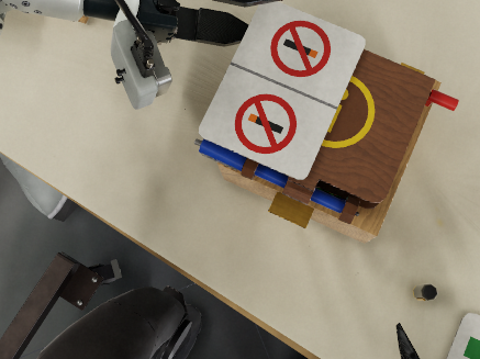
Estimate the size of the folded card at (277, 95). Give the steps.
True size ≈ 12.7 cm
Endpoints: (250, 159), (312, 16)
Apparent size = √((312 − 250)² + (159 − 16)²) = 156 px
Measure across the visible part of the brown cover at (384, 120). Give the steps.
True size ≈ 11.8 cm
Endpoints: (340, 197), (414, 70)
Apparent size = √((414 − 340)² + (197 − 70)²) = 147 px
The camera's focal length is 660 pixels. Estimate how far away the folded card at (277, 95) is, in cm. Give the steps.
Depth = focal length × true size ÷ apparent size = 660 × 12.7 ÷ 156 = 53.7 cm
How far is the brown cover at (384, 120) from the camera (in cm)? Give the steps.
Depth = focal length × true size ÷ apparent size = 660 × 11.8 ÷ 147 = 53.0 cm
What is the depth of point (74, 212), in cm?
140.1
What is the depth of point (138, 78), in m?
0.465
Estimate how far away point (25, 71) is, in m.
0.652
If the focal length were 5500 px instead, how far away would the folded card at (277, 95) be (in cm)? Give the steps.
Depth = focal length × true size ÷ apparent size = 5500 × 12.7 ÷ 156 = 447.8 cm
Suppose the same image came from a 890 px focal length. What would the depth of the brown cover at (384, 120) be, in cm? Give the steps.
Depth = focal length × true size ÷ apparent size = 890 × 11.8 ÷ 147 = 71.4 cm
